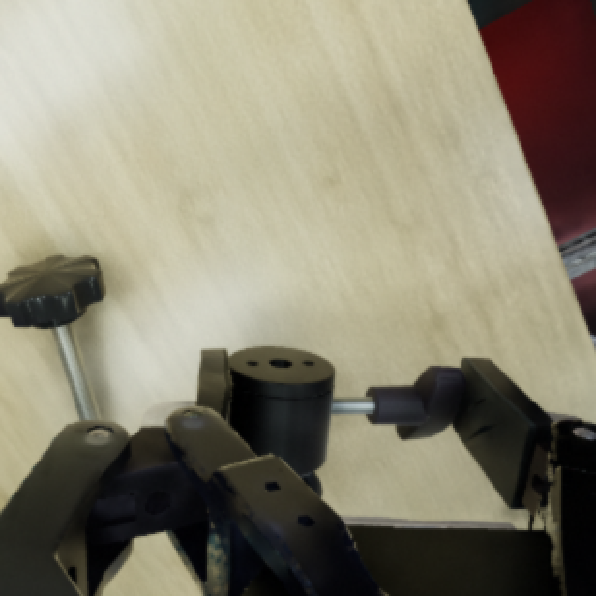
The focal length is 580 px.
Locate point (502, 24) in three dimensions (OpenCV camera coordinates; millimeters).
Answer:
(302, -421, 958)

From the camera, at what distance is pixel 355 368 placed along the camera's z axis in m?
0.224

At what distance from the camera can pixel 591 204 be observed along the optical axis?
3.508ft

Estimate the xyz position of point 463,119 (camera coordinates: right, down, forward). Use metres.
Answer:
(0.052, -0.058, 0.201)

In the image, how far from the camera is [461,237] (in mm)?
213

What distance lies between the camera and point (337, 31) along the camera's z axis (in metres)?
0.187

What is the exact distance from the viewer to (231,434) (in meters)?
0.110

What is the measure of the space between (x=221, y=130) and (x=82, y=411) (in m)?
0.109

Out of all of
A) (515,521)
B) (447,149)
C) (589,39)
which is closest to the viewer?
(447,149)

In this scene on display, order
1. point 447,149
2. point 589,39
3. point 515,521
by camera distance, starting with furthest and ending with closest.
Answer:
point 589,39, point 515,521, point 447,149

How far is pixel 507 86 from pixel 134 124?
929mm

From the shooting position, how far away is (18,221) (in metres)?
0.189

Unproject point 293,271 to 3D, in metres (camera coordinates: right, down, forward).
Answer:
(-0.004, -0.009, 0.209)

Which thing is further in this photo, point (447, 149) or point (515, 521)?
point (515, 521)

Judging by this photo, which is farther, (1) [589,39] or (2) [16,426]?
(1) [589,39]

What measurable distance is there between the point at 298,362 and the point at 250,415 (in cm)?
2.1

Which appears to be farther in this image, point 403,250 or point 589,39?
point 589,39

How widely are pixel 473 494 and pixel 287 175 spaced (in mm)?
150

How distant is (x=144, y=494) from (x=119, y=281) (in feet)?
0.355

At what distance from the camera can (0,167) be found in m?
0.183

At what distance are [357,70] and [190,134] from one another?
0.057 m

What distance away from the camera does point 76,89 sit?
0.589 feet

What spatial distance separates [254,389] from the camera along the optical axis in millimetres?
143
